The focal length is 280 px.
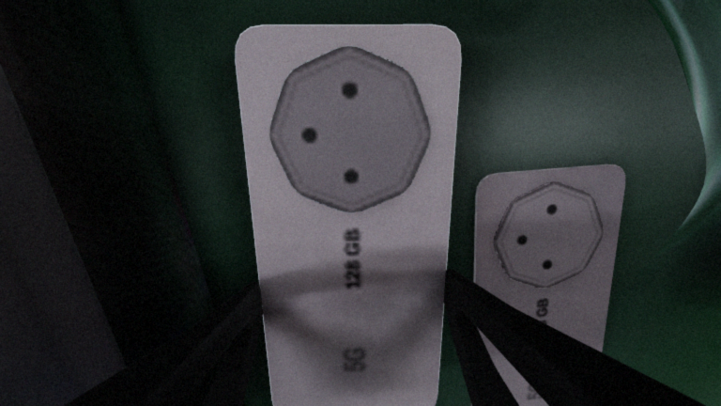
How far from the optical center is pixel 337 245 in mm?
108

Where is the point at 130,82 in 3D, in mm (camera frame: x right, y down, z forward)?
(-94, -49, 112)

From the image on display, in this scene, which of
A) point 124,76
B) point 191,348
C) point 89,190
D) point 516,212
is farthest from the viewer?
point 516,212

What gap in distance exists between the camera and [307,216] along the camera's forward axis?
10.5cm

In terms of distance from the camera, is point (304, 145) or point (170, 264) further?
point (170, 264)

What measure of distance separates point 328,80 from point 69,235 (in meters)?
0.092

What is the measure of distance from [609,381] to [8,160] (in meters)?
0.153

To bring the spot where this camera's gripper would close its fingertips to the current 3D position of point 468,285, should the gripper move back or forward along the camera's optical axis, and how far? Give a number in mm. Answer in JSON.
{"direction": "back", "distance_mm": 20}

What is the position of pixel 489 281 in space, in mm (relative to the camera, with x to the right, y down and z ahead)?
(68, 41, 145)

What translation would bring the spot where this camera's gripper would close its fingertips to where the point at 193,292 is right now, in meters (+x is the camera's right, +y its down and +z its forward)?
(-0.075, 0.008, 0.016)

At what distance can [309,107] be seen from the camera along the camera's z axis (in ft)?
0.310

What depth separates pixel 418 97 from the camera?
3.72 inches

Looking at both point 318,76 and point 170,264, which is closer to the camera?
point 318,76

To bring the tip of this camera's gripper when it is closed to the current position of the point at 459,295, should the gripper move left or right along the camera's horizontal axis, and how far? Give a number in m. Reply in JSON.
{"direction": "right", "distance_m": 0.038}

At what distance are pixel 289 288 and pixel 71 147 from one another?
84 millimetres

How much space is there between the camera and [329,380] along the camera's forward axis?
0.123m

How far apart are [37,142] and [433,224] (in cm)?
12.5

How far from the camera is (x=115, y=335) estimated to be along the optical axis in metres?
0.091

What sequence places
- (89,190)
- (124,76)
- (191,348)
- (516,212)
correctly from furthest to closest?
(516,212) → (124,76) → (89,190) → (191,348)

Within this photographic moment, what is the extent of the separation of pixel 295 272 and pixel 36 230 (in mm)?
78

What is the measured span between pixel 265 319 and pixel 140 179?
0.075 m

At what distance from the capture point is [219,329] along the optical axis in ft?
0.257

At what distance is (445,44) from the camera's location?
92 millimetres

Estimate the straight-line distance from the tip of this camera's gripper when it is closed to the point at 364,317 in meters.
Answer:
0.014

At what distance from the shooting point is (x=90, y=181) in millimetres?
90

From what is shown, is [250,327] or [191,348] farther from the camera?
[250,327]

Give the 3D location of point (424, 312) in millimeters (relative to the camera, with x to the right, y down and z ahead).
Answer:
(27, 46, 116)
